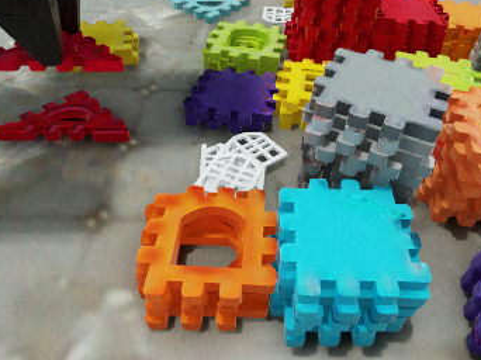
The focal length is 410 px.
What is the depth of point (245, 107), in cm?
25.0
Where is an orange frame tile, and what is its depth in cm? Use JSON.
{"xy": [248, 311], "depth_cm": 16.5}
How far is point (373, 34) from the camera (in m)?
0.292
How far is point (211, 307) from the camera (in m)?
0.165
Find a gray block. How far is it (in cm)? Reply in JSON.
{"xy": [380, 99], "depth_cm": 16.5}
